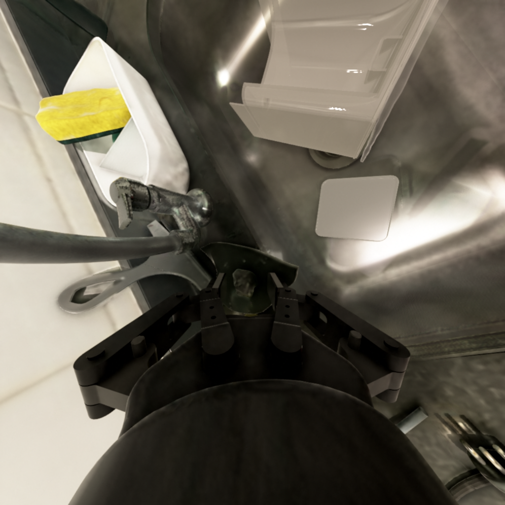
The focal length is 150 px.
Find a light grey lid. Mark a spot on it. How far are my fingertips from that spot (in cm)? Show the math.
Where the fingertips would meet: at (247, 285), depth ≈ 15.3 cm
Light grey lid: at (342, 218), depth ≈ 25.5 cm
Forward = object depth - fingertip depth = 25.5 - 15.3 = 10.2 cm
Right of the fingertips ≈ 16.1 cm
Down from the fingertips ≈ -9.0 cm
Distance = √(forward² + right² + down²) = √(10.2² + 16.1² + (-9.0)²) = 21.1 cm
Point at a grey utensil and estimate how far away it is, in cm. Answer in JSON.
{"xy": [174, 267], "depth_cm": 20.4}
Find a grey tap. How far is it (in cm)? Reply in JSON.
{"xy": [26, 248], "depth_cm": 6.1}
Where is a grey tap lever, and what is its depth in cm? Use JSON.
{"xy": [136, 198], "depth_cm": 12.7}
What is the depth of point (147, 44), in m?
0.20
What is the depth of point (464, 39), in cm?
17.0
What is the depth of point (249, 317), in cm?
8.5
